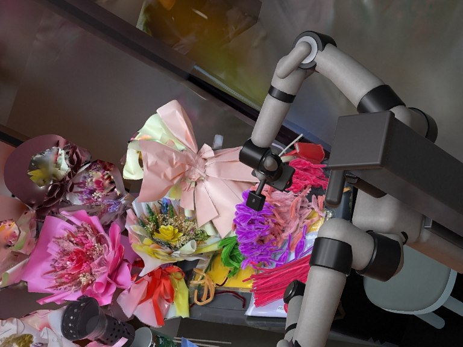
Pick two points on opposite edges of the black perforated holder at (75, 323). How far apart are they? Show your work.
Real span: about 26.4 cm
Edge pixels: (61, 316), (131, 325)
Span in the image = sqrt((131 - 61)^2 + (325 - 316)^2) = 71 px
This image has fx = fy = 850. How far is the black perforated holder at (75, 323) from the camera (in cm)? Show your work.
Distance from the camera = focal length * real span / span in the image = 850 * 26.4 / 71 = 316.1 cm
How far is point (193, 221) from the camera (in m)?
2.934
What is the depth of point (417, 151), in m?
1.622
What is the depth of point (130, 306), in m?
3.017
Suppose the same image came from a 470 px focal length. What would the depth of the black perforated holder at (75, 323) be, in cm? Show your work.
Distance from the camera = focal length * real span / span in the image = 470 * 26.4 / 71 = 174.8 cm
